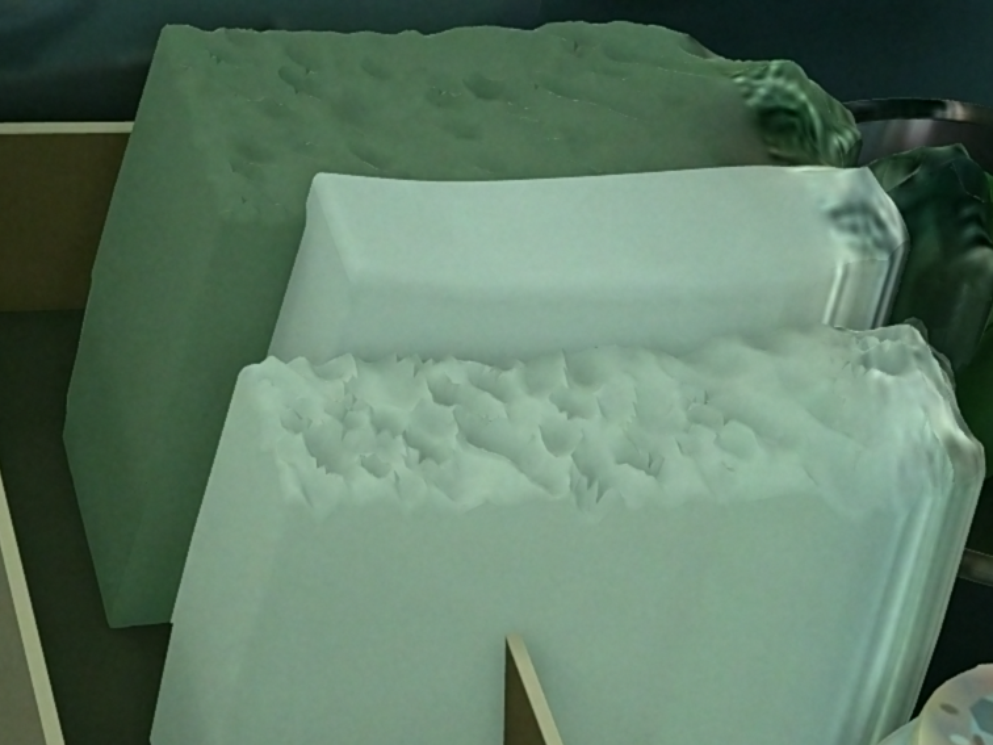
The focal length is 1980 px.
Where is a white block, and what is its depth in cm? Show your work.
Pixel: (533, 293)
Endpoints: (291, 271), (906, 261)
Span in the image = √((906 − 291)² + (271 − 261)²) = 615 px
Physical span ≈ 21.6 cm
Distance = focal length × physical span ÷ span in the image = 1980 × 21.6 ÷ 615 = 69.5 cm
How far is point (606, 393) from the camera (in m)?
0.670
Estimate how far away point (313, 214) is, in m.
0.677
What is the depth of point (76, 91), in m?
0.785
